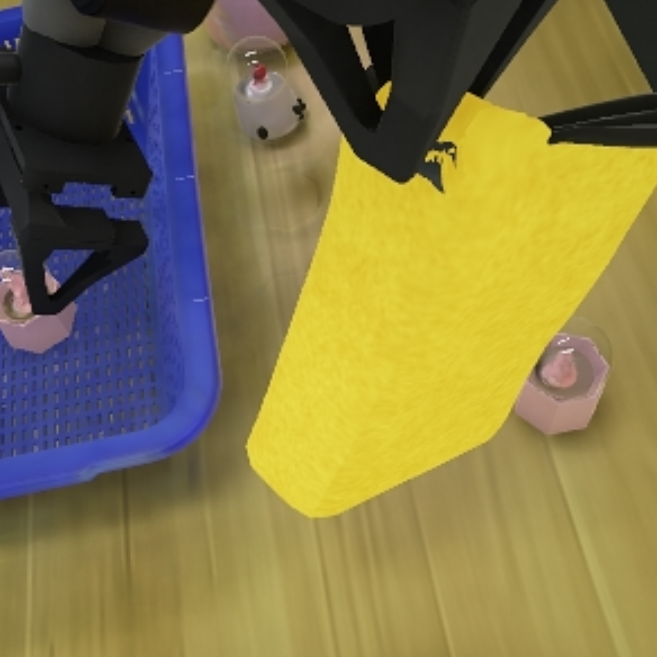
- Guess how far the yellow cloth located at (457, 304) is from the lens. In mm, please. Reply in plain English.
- 197mm.
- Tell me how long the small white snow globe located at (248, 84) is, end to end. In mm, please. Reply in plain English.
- It measures roughly 70mm.
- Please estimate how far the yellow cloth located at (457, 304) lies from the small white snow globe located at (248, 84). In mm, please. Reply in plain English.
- 386mm
